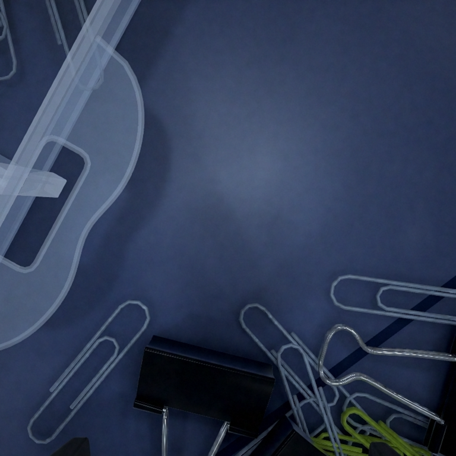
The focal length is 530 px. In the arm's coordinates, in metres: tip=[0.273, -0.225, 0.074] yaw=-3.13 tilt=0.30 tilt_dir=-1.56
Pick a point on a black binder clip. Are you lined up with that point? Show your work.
Black binder clip: pixel (221, 384)
Spot straight below the gripper: (230, 412)
Error right in the picture ≈ -0.002 m
Error up in the picture ≈ 0.009 m
Picture right, in the arm's axes = (cos(yaw), sin(yaw)) = (cos(-3.13), sin(-3.13)) = (-1.000, -0.012)
Picture up, in the arm's axes = (-sin(yaw), cos(yaw)) = (0.012, -1.000)
Move = error right × picture right + error up × picture up = -0.002 × (-1.000, -0.012) + 0.009 × (0.012, -1.000) = (0.002, -0.009) m
New position = tip + move = (0.273, -0.225) + (0.002, -0.009) = (0.275, -0.234) m
Length of the move = √(0.002² + (-0.009)²) = 0.009 m
Lined up (within 0.02 m)? 0.009 < 0.02, so yes
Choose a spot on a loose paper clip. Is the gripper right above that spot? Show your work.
Loose paper clip: pixel (106, 337)
Spot straight below the gripper: (230, 412)
Error right in the picture ≈ -0.033 m
Error up in the picture ≈ 0.017 m
Picture right, in the arm's axes = (cos(yaw), sin(yaw)) = (cos(-3.13), sin(-3.13)) = (-1.000, -0.012)
Picture up, in the arm's axes = (-sin(yaw), cos(yaw)) = (0.012, -1.000)
Move = error right × picture right + error up × picture up = -0.033 × (-1.000, -0.012) + 0.017 × (0.012, -1.000) = (0.033, -0.017) m
New position = tip + move = (0.273, -0.225) + (0.033, -0.017) = (0.306, -0.242) m
Length of the move = √(0.033² + (-0.017)²) = 0.037 m
Lined up (within 0.02 m)? 0.037 ≥ 0.02, so no
